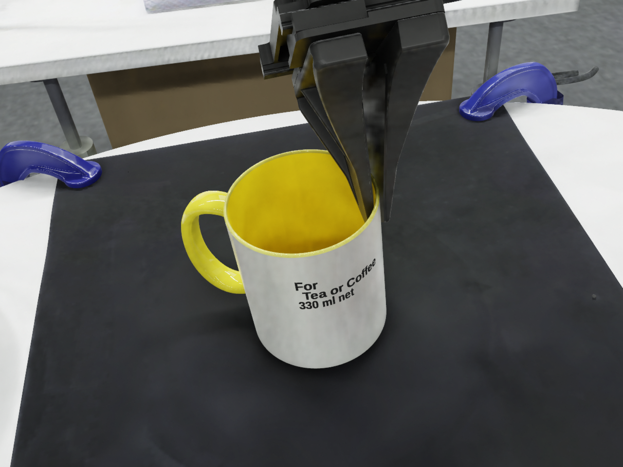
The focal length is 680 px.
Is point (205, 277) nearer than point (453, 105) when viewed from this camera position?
Yes

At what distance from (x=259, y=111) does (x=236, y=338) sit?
51.9 cm

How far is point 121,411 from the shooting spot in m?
0.392

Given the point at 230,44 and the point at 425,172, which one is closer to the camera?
the point at 425,172

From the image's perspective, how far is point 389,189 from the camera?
34.3 centimetres

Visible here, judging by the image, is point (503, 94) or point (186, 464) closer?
point (186, 464)

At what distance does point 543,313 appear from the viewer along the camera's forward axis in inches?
16.36

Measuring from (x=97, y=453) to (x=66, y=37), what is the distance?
453 mm

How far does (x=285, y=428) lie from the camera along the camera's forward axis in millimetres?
375

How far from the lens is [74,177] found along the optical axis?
0.543 metres

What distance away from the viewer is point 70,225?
511 millimetres

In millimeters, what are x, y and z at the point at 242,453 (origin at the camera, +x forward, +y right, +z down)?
(367, -37, 118)

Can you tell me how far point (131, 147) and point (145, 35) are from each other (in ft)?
0.490

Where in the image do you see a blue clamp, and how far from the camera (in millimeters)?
(491,91), 560 millimeters

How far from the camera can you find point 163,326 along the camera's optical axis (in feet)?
1.423

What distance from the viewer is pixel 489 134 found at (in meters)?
0.546

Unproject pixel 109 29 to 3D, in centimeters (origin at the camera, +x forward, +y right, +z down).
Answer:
(68.2, -20.2, -20.4)
